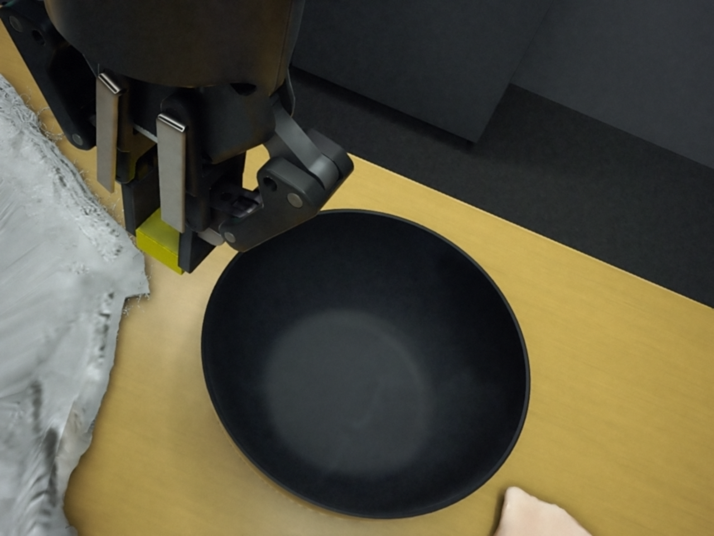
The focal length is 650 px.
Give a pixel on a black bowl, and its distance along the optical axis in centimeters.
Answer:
[357,303], 41.0 centimeters

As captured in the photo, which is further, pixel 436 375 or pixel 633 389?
pixel 633 389

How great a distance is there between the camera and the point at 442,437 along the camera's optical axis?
372 millimetres

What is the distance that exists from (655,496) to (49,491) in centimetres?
33.9

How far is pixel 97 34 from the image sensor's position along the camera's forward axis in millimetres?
170

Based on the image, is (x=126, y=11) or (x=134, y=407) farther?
(x=134, y=407)

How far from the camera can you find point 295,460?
35.5 centimetres

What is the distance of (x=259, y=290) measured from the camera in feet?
1.222

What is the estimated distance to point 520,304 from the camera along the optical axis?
45.3 centimetres

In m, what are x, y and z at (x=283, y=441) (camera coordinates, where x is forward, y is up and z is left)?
(0.359, -0.095, 0.040)

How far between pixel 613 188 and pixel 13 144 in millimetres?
1930

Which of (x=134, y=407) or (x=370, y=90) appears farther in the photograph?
(x=370, y=90)

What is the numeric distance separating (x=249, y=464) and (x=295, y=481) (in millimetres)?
53

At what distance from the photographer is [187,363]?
37.6 cm

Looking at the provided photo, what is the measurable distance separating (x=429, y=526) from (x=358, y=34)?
1618mm

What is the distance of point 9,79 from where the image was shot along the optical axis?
45.8cm

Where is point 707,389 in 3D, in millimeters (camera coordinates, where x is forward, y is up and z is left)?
(449, -84, -240)

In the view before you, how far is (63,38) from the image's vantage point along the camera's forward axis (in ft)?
0.750
